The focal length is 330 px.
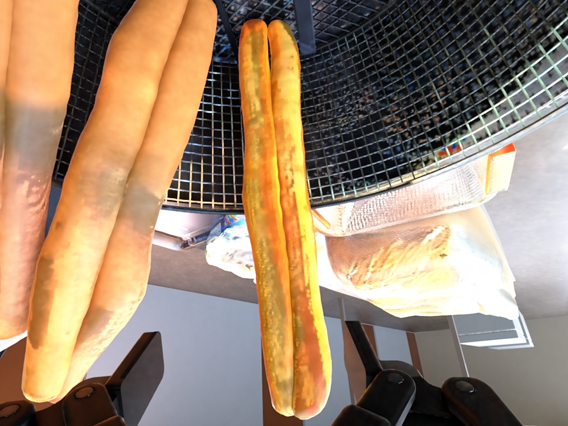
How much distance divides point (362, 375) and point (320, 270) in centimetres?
73.0

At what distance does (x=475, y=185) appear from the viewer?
0.44 meters

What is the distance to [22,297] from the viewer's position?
0.23m

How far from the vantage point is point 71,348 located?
23.7cm

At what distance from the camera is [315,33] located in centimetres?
36.5

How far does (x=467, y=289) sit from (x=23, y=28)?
22.48 inches

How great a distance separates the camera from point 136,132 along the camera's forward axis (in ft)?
0.84

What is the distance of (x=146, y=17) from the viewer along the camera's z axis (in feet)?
0.85

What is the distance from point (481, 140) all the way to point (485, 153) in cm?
2.0

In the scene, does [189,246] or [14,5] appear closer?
[14,5]

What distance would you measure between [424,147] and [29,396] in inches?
14.39

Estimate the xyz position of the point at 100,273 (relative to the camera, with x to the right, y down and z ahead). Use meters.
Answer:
(-0.137, 0.045, 0.248)

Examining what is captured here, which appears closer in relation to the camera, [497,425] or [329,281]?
[497,425]

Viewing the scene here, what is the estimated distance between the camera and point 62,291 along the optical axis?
228mm

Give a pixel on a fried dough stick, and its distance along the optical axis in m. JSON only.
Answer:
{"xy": [298, 321], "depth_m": 0.268}

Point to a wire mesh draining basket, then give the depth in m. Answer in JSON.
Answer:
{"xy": [304, 17], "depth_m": 0.335}

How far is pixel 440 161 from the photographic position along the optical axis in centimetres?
29.6

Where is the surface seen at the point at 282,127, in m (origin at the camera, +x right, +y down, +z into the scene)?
(-0.001, -0.077, 0.300)

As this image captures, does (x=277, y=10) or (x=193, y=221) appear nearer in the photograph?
(x=277, y=10)
